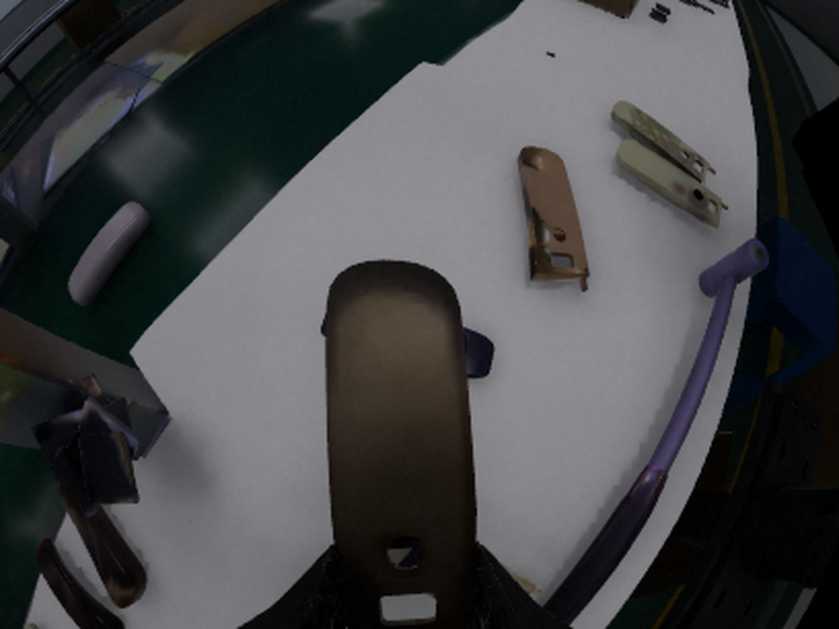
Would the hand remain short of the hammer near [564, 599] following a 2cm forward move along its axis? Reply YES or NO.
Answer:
YES
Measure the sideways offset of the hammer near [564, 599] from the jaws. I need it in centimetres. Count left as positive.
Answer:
-7.7
